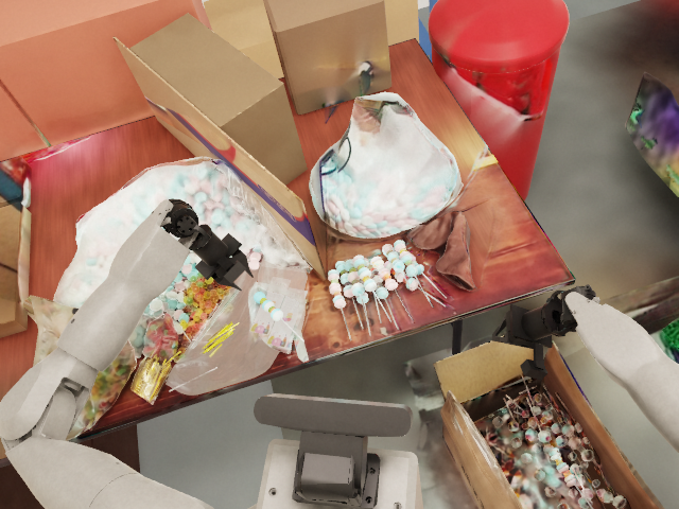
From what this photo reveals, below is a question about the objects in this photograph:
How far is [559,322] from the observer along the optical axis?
1.145 metres

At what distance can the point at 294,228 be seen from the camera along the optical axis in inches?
53.04

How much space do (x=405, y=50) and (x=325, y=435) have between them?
1.451 m

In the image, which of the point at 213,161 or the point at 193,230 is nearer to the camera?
the point at 193,230

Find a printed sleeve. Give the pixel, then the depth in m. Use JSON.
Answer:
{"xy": [258, 325], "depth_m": 1.375}

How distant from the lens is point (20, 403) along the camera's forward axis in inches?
39.45

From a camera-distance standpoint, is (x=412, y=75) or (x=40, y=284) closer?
(x=40, y=284)

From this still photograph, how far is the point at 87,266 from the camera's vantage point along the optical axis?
4.504 feet

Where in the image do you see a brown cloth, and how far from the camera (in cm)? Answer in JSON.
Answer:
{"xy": [454, 230], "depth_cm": 136.0}

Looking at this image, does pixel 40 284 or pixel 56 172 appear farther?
pixel 56 172

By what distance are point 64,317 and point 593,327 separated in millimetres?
1082

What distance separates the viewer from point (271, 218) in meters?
1.416

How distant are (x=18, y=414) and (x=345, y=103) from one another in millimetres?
1164

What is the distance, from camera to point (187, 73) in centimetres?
144.2

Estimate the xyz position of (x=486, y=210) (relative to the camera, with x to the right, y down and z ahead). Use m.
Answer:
(0.359, -0.108, 1.468)

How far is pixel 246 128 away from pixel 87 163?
0.644 metres

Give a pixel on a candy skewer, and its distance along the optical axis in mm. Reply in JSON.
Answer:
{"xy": [566, 471], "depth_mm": 1444}

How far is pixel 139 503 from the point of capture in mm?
816

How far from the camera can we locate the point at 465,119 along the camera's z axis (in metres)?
1.643

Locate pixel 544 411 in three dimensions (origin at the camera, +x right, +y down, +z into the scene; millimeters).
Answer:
(522, 400, 1528)
